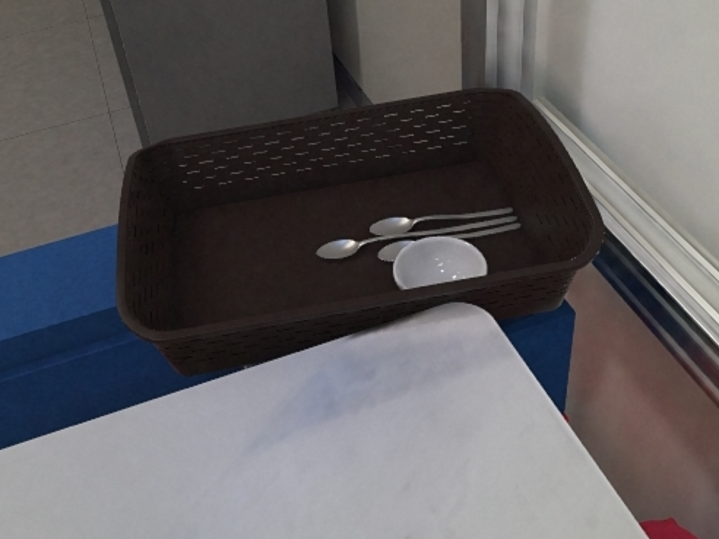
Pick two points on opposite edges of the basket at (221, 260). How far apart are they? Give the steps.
Real size ~ 41.1 cm
Edges: (115, 269), (585, 183)
Size in pixels = sqrt((585 - 115)**2 + (269 - 183)**2) = 478 px
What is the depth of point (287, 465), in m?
0.58
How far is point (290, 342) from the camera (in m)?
0.70
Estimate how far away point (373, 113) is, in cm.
88.2
